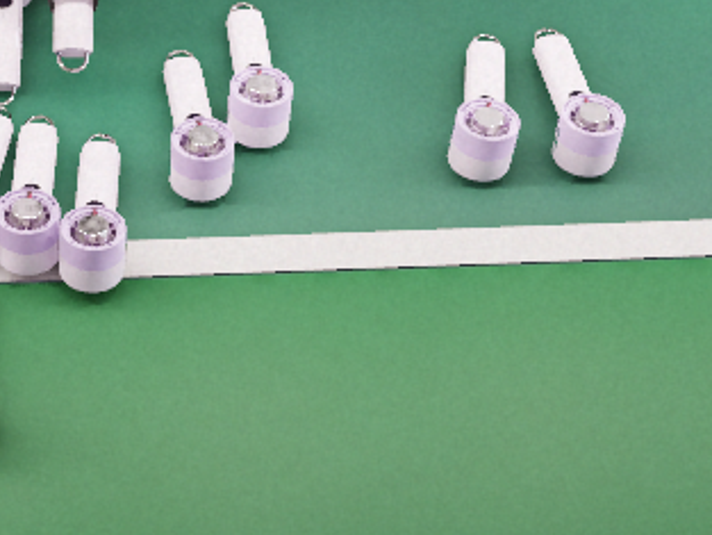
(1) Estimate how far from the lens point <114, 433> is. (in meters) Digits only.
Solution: 1.74
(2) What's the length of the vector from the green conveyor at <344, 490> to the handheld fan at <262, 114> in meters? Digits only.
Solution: 0.40
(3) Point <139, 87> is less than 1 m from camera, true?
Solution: no
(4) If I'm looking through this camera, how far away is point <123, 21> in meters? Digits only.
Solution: 2.03
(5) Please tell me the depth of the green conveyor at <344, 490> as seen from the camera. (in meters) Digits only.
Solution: 1.74
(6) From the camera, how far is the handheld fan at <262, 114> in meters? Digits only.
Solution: 1.91
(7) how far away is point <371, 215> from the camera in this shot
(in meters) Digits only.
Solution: 1.93
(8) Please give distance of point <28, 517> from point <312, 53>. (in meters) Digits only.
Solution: 0.63
